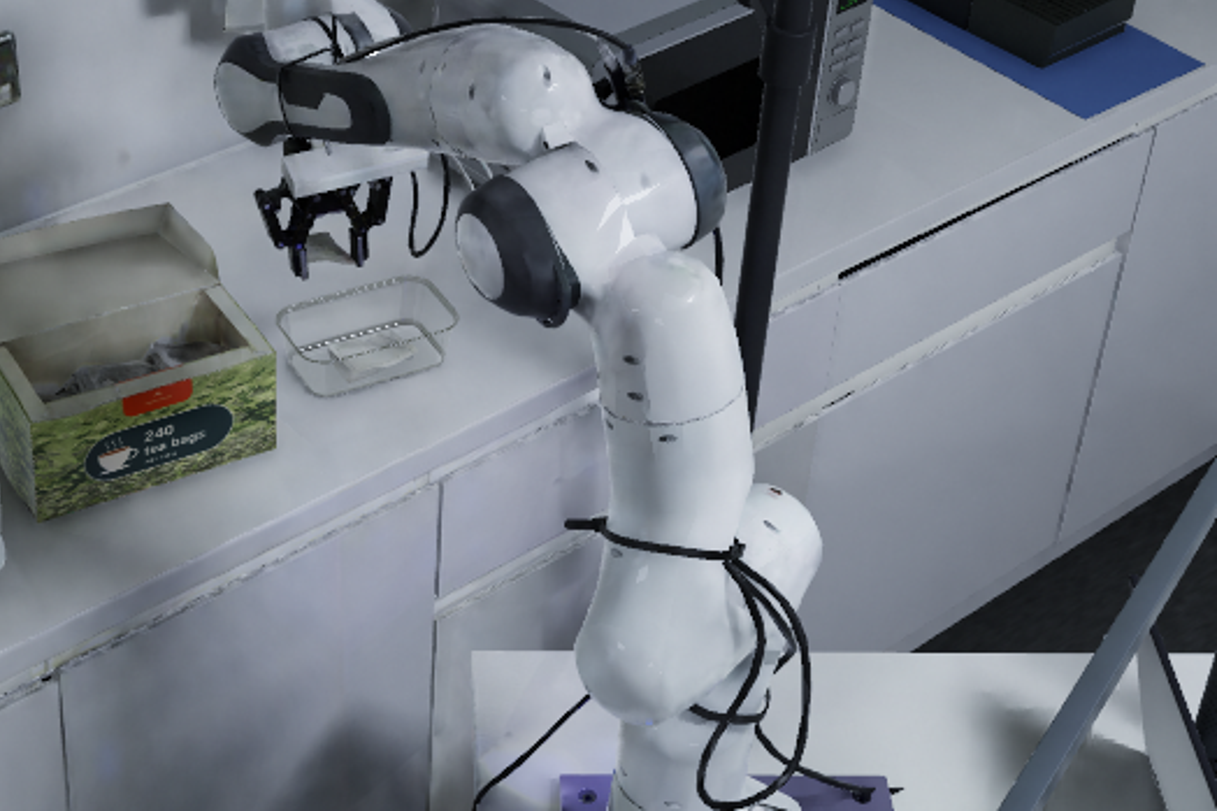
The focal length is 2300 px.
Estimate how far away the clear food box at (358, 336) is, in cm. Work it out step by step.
True size ~ 18.1 cm
Edges: (288, 356), (454, 310)
Size in the image = sqrt((454 - 288)**2 + (356 - 310)**2) = 172 px
Distance = focal length * true size / size in the image = 2300 * 18.1 / 172 = 242.0 cm
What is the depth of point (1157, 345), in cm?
330.0
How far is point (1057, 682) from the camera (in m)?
2.25
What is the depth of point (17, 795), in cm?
212.9
